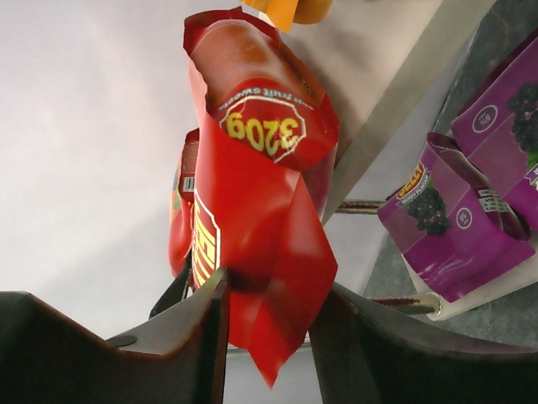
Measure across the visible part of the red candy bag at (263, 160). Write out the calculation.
Real span ≈ 19.8 cm
Edges: (258, 18), (273, 384)
Apparent span = sqrt((273 - 258)^2 + (384 - 18)^2) = 366 px
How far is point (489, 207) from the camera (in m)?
0.317
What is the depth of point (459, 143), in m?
0.340
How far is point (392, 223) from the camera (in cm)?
44.2
